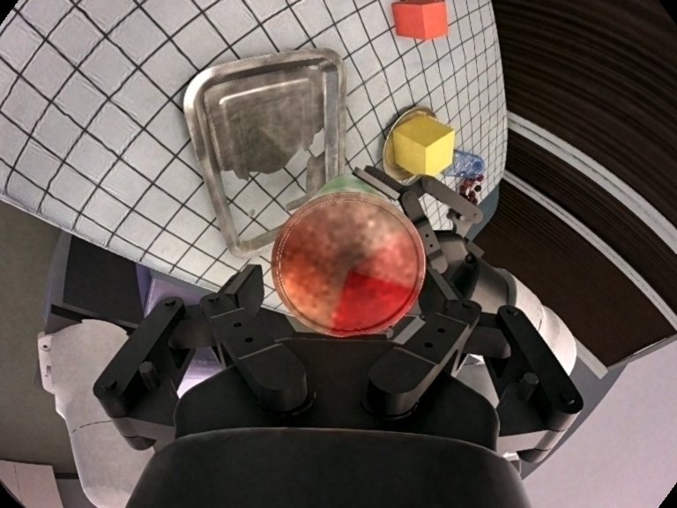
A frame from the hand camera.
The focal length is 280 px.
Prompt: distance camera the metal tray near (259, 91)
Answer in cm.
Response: It's about 25.3 cm away.

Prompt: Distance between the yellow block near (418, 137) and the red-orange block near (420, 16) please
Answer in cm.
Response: Looks like 17.9 cm.

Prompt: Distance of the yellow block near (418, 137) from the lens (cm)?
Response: The depth is 38.0 cm.

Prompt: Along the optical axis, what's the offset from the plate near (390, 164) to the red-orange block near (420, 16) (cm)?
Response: That's about -21.3 cm.

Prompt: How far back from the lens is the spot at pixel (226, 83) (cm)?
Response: Approximately 22.7 cm.

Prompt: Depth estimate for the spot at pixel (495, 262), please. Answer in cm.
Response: It's 139.6 cm away.

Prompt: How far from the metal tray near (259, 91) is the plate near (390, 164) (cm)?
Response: That's roughly 26.2 cm.

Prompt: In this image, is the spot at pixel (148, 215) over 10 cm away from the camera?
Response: Yes

